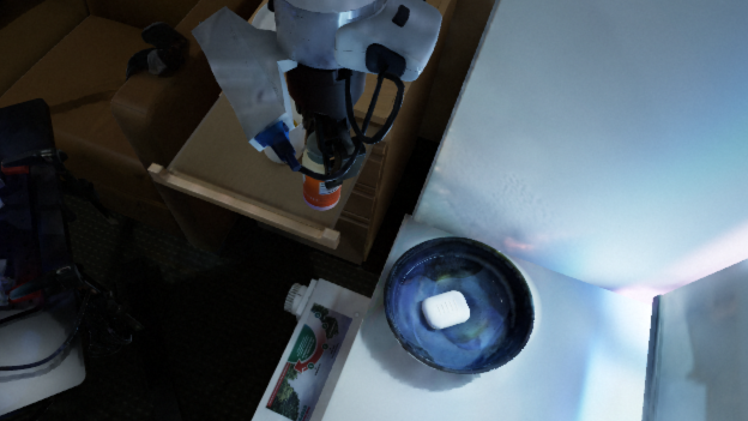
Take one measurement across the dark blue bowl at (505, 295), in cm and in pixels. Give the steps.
Actual size ≈ 18.9 cm
Edges: (383, 305), (534, 305)
Size in the image = 534 - 383 = 151 px
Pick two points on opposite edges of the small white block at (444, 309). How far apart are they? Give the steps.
Actual size ≈ 6.1 cm
Edges: (424, 316), (467, 303)
Size in the image = sqrt((467 - 424)^2 + (316 - 303)^2) = 45 px
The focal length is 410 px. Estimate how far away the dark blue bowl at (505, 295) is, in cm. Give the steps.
Distance from the camera = focal length * actual size / size in the image = 410 * 18.9 / 151 = 51.3 cm
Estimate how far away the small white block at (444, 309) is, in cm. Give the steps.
Distance from the camera = focal length * actual size / size in the image = 410 * 6.1 / 45 = 55.6 cm
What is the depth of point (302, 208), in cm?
75.7
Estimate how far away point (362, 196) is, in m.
1.01
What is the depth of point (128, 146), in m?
1.11
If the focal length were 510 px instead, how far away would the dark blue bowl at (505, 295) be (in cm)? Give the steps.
Distance from the camera = focal length * actual size / size in the image = 510 * 18.9 / 151 = 63.8 cm
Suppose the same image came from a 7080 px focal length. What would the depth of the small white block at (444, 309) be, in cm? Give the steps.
Distance from the camera = focal length * actual size / size in the image = 7080 * 6.1 / 45 = 959.7 cm
